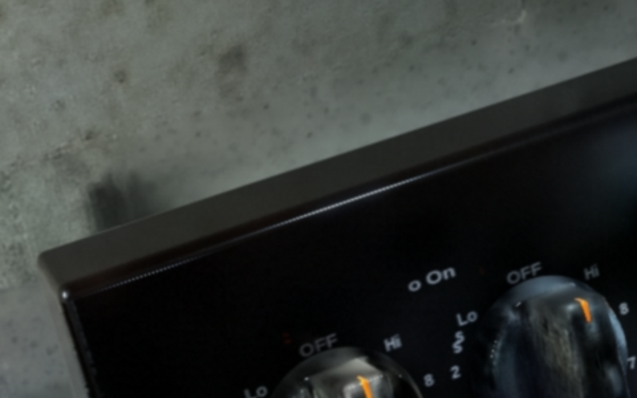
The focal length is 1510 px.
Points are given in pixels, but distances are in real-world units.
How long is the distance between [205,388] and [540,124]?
0.14 metres

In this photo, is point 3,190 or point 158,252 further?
point 3,190

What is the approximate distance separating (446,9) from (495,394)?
166mm

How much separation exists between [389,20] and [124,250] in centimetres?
16.1

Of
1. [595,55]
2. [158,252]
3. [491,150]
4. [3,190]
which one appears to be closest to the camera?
[158,252]

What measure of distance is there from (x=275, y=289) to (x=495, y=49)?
0.572ft

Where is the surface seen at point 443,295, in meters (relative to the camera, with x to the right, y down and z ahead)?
(0.040, 0.030, 0.478)

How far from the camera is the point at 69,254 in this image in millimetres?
461

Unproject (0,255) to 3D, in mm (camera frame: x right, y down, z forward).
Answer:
(-112, 20, 538)

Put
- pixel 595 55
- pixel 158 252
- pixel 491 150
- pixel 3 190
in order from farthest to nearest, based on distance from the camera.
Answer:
pixel 595 55 → pixel 3 190 → pixel 491 150 → pixel 158 252

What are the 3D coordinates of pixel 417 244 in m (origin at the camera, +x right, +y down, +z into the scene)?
(0.031, 0.014, 0.473)

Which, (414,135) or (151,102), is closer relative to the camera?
(414,135)

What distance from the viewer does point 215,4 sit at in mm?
537

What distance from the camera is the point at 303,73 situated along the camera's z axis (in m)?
0.56

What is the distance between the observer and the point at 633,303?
50.0 cm

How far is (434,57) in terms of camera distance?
1.898 feet

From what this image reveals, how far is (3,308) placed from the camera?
0.55 m

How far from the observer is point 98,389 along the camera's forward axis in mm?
445

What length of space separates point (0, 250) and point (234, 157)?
90 mm

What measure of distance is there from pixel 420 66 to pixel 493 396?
15.2cm

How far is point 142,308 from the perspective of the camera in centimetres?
44.7

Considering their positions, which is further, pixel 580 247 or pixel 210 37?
pixel 210 37

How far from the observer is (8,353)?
0.55 metres
